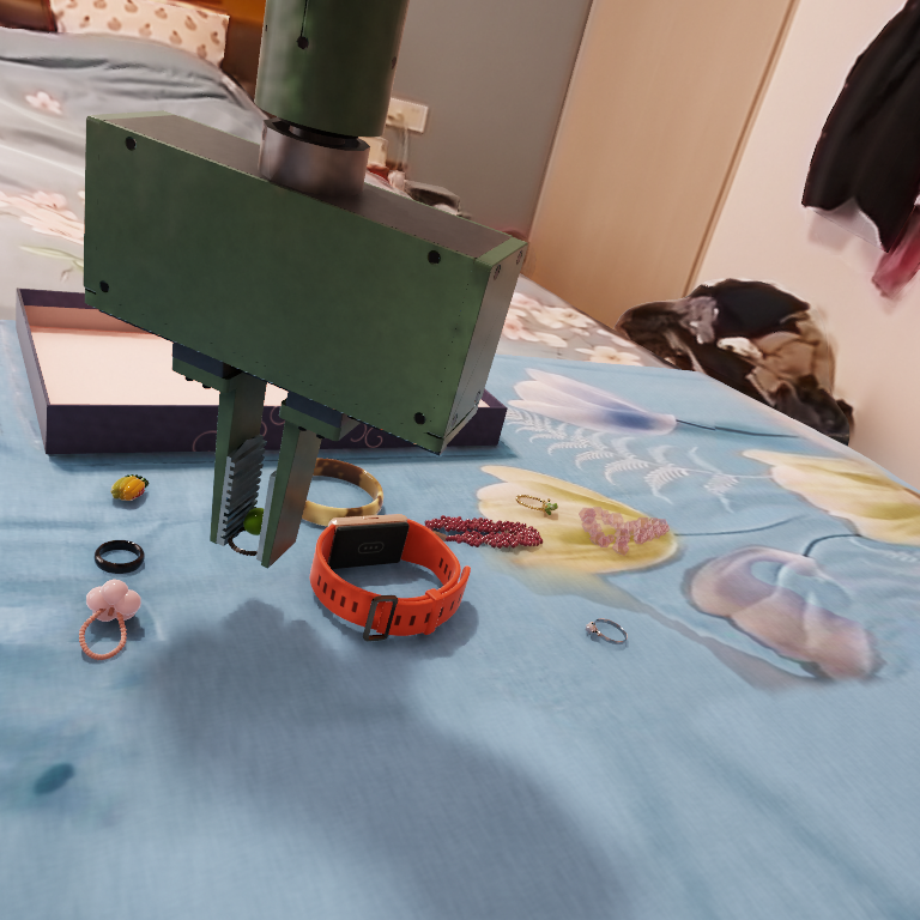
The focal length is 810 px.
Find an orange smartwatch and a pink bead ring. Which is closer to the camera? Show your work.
Orange smartwatch: at (389, 615), depth ~ 36.8 cm
Pink bead ring: at (126, 606), depth ~ 33.3 cm
Comparison: 33.3 < 36.8
Closer to the camera: pink bead ring
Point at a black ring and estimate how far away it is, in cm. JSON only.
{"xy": [117, 545], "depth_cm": 38.4}
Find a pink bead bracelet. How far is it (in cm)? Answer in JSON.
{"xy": [648, 531], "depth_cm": 52.6}
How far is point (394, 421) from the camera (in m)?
0.29
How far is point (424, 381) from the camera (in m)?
0.28
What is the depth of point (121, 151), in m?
0.28
